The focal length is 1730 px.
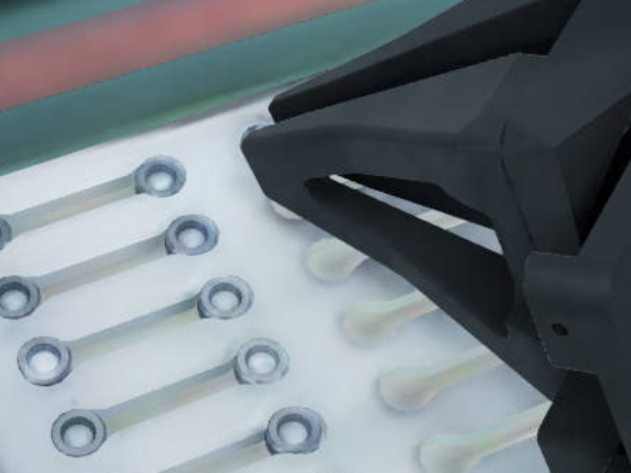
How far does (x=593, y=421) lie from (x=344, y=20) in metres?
0.146

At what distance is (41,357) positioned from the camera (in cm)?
32.1

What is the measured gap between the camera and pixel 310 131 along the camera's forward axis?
305 mm

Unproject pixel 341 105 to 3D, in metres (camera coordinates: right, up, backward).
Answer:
(0.005, 0.023, -0.303)

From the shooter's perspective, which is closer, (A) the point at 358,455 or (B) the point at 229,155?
(A) the point at 358,455

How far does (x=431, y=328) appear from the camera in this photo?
0.330 metres

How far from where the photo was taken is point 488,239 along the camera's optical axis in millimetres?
343

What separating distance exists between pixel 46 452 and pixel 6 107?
0.092 metres

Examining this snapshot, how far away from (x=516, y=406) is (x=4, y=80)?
0.133m

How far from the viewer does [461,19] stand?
0.970ft

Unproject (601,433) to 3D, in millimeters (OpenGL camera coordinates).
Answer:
(45, -31, -271)

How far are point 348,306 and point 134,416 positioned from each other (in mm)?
46

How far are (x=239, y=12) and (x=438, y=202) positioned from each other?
0.281ft

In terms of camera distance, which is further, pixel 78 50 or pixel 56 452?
pixel 78 50

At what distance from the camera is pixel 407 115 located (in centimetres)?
28.0

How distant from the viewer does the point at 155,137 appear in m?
0.350

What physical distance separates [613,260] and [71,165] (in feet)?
0.475

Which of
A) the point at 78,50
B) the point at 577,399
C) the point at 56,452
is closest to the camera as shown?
the point at 577,399

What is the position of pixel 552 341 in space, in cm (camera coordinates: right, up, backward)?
(3.3, -1.5, -24.2)

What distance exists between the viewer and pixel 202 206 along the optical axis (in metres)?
0.342

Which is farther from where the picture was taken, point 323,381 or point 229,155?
point 229,155

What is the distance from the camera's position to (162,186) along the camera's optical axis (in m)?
0.345

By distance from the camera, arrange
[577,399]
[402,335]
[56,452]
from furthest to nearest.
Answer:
[402,335] > [56,452] > [577,399]
